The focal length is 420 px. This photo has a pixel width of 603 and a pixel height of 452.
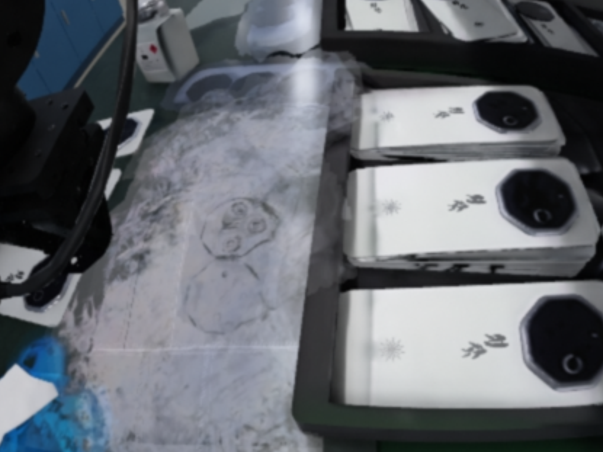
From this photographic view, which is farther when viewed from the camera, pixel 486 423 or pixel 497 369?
pixel 497 369

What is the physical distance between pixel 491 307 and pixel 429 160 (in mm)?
144

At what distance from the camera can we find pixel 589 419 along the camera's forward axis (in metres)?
0.158

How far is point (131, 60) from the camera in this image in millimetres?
157

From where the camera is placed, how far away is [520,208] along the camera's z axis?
242 millimetres

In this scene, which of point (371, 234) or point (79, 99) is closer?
point (79, 99)

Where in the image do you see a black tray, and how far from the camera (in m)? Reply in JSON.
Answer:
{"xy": [375, 53], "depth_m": 0.410}

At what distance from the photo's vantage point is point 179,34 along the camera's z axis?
43.8cm

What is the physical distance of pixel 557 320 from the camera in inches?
7.66

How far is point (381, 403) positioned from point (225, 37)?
504 millimetres

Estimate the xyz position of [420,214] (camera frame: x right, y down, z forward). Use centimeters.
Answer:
(7.7, -0.8, 26.2)

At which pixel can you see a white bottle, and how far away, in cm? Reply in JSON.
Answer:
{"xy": [163, 38], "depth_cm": 41.7}

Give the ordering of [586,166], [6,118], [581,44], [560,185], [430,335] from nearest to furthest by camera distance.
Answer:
[6,118], [430,335], [560,185], [586,166], [581,44]

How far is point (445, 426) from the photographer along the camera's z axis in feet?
0.552

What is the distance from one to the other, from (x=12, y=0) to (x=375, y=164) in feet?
0.901

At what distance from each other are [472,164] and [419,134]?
54 mm

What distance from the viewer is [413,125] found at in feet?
1.047

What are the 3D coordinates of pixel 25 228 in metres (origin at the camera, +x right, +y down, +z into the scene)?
(-0.179, -0.003, 0.230)

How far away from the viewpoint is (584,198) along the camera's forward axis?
0.235 m
